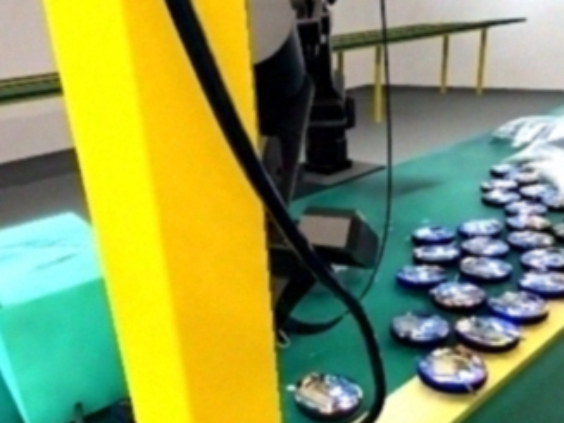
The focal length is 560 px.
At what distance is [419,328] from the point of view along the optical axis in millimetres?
432

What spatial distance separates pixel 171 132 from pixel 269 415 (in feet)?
0.392

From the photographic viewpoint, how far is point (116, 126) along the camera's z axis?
6.53 inches

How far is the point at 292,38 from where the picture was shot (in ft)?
1.122

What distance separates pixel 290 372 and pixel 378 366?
18.6 centimetres

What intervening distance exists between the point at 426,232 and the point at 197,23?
0.538 meters

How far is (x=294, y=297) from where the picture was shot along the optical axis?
392 millimetres

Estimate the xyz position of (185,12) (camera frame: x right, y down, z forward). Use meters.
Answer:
(-0.019, -0.037, 0.111)

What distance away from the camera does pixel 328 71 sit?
813mm

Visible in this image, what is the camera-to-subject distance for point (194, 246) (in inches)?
6.93

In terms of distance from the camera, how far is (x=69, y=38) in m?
0.172

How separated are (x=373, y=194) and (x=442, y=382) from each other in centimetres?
46.2

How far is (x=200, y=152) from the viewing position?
17.2 centimetres

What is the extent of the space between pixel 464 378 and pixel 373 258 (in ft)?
0.326

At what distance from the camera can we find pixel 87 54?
16.7cm

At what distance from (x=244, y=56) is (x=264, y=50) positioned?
0.530 ft

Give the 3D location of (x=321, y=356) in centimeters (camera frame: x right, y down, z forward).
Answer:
(3.0, 11.1, 42.1)

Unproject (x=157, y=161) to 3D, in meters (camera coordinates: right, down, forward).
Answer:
(-0.036, -0.014, 0.162)
